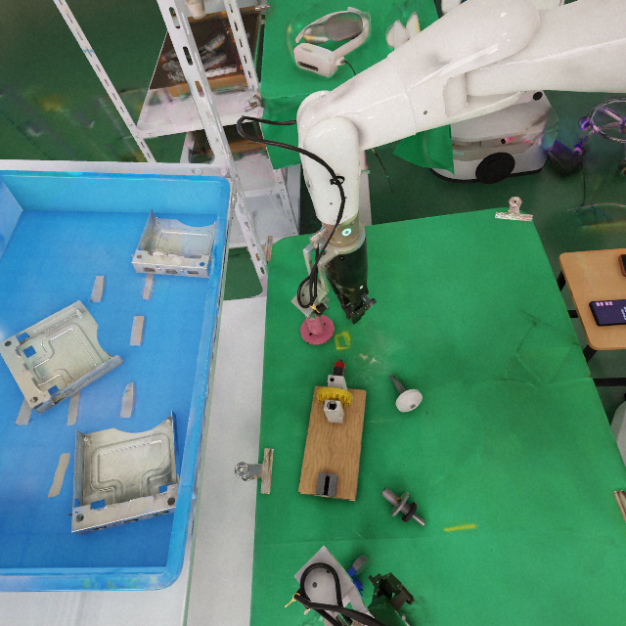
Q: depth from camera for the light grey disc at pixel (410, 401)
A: 761 mm
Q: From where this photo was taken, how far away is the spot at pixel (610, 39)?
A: 399 mm
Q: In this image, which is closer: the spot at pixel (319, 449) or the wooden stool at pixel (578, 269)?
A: The spot at pixel (319, 449)
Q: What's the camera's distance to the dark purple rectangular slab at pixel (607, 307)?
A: 1220 mm
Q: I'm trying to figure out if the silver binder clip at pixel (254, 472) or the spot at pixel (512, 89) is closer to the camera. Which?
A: The spot at pixel (512, 89)
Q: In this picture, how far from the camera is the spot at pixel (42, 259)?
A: 680 mm
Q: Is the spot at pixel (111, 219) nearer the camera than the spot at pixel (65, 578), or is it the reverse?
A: The spot at pixel (65, 578)
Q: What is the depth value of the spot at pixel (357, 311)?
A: 810 mm
